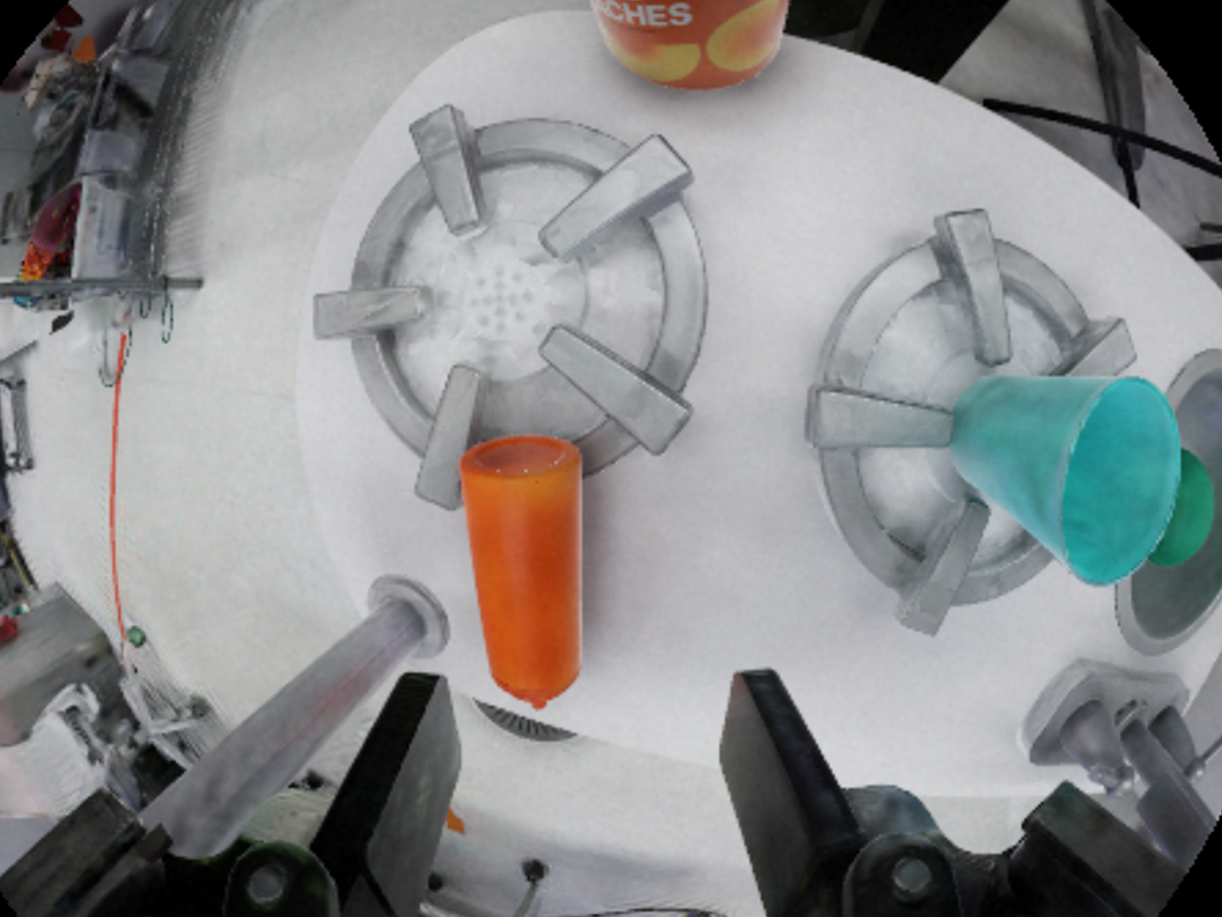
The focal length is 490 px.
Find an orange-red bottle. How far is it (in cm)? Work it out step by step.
Location: (512, 583)
Edges: (472, 562), (581, 562)
Size in pixels = 581 - 472 = 109 px
Real size: about 3.3 cm
Distance = focal length * real size / size in pixels = 490 * 3.3 / 109 = 14.8 cm
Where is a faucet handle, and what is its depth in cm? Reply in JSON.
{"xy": [1080, 734], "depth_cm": 12.3}
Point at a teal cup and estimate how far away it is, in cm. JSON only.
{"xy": [1047, 432], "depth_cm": 7.3}
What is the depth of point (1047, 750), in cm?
14.2
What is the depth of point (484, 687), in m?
0.212
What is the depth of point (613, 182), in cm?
12.0
